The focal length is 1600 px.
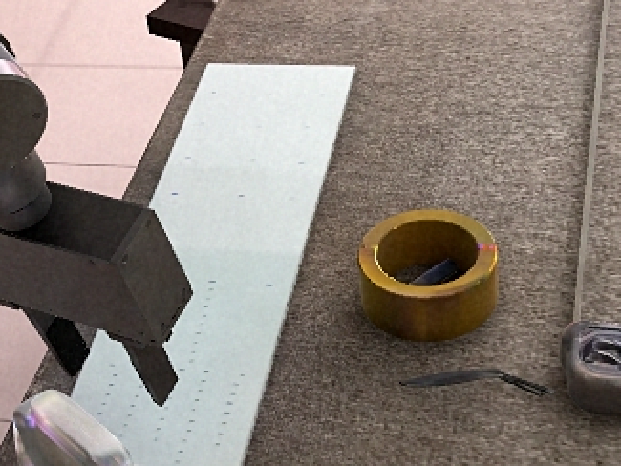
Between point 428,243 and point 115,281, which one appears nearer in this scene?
point 115,281

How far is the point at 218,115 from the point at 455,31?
9.80 inches

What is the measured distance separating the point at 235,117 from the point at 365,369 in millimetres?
345

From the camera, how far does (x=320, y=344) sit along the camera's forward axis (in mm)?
1205

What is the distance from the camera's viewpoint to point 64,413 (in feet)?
2.60

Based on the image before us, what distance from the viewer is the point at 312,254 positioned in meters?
1.29

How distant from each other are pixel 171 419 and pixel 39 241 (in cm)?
26.9

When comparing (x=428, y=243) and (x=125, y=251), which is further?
(x=428, y=243)

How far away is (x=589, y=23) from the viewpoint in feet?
4.96

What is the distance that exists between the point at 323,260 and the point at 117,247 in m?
0.40

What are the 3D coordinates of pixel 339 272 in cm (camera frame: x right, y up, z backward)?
(2.2, -3.1, -126.8)

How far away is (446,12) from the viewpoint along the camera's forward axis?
61.05 inches

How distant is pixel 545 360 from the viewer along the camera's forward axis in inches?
46.18

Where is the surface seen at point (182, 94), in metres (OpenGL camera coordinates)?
(-0.119, 0.129, -1.482)

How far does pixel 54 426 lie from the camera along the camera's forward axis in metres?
0.79

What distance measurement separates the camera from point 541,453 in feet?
3.62

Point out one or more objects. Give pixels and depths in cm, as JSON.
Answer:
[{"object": "yellow roll", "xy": [449, 319], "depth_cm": 118.4}]
